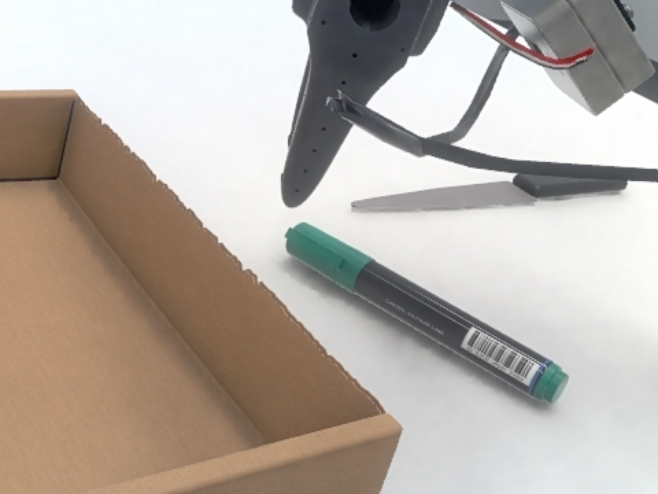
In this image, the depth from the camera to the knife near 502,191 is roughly 21.7 inches.
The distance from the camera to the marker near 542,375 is 14.0 inches.
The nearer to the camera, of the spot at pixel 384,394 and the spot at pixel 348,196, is the spot at pixel 384,394.
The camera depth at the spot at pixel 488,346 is 14.4 inches.
